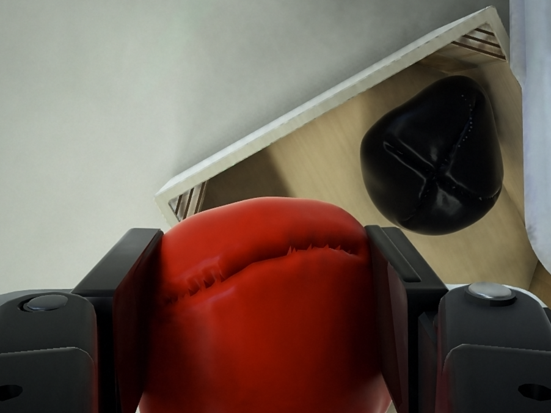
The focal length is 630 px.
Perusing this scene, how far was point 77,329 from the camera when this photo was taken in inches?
2.64

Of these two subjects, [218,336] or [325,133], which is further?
[325,133]

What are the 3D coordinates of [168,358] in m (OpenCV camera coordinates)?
(-0.016, 0.023, 0.095)

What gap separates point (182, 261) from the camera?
0.101m

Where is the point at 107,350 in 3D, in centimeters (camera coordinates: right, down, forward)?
(-2.2, 1.9, 8.3)

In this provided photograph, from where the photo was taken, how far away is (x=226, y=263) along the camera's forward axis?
0.097m

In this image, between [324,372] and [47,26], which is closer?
[324,372]

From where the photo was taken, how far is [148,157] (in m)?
0.273

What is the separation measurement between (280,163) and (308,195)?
0.74 inches

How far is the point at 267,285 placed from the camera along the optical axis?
0.313 ft

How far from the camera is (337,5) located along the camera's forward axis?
26.9 centimetres

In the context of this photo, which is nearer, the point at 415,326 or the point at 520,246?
the point at 415,326

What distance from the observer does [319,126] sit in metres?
0.273

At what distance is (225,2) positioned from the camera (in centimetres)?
26.6

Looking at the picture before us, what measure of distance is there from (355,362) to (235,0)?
20.3cm

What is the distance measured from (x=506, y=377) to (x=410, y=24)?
0.246 meters

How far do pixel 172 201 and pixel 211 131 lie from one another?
0.222ft

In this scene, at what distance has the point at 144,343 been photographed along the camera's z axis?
101 millimetres

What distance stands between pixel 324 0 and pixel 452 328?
0.741 ft

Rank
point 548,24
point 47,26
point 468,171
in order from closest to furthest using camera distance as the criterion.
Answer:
point 548,24
point 468,171
point 47,26

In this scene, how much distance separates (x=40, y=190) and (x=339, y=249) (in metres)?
0.201

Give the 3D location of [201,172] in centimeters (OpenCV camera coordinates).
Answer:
(-2.5, -1.1, 21.1)

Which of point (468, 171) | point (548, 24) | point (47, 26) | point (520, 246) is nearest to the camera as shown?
point (548, 24)
